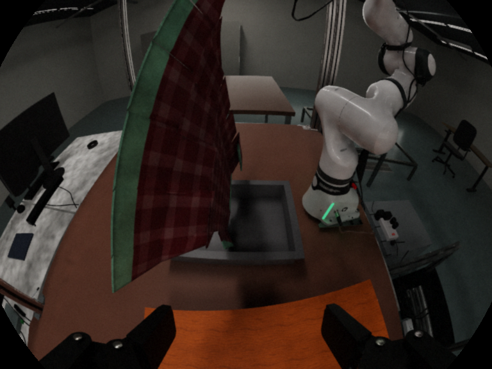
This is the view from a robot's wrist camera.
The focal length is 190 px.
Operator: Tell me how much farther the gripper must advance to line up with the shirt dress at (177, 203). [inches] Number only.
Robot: 4.6
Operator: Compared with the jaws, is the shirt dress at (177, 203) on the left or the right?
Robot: left
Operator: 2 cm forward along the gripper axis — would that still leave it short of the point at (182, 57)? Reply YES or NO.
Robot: YES
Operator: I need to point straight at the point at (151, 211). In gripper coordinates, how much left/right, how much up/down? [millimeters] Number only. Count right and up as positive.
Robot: (-103, 61)
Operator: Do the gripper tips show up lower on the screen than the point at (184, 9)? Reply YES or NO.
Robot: YES
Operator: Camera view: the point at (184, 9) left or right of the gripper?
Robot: left
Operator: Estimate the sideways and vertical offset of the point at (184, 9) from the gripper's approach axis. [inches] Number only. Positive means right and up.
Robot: (-2.7, 10.8)
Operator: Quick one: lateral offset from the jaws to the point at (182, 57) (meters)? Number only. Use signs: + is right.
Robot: -0.071
